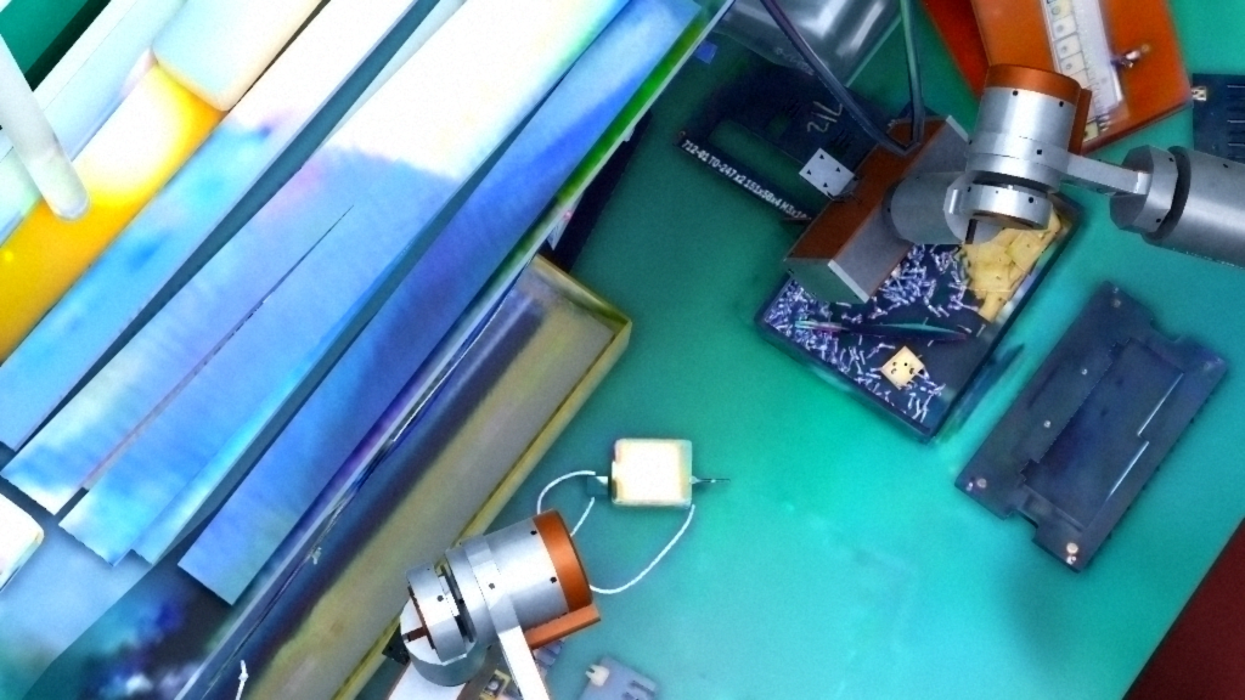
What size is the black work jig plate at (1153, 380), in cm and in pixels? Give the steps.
Actual size ≈ 19.1 cm
Edge pixels: (1023, 517), (1158, 331)
Size in pixels = √((1158 − 1023)² + (517 − 331)²) = 230 px
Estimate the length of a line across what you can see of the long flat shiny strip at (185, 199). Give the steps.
Actual size ≈ 4.8 cm
Edge pixels: (166, 182), (216, 227)
Size in pixels = √((216 − 166)² + (227 − 182)²) = 67 px
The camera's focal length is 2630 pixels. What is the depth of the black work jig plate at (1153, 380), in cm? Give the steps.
Distance from the camera = focal length × actual size / size in pixels = 2630 × 19.1 / 230 = 218.4 cm
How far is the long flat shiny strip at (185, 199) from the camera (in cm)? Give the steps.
Distance from the camera = focal length × actual size / size in pixels = 2630 × 4.8 / 67 = 188.4 cm
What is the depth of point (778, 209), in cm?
212.5
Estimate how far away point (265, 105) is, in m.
1.849
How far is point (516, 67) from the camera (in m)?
1.846
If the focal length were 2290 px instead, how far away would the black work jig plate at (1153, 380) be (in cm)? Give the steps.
Distance from the camera = focal length × actual size / size in pixels = 2290 × 19.1 / 230 = 190.2 cm
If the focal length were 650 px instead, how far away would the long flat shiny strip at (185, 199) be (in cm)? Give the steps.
Distance from the camera = focal length × actual size / size in pixels = 650 × 4.8 / 67 = 46.6 cm
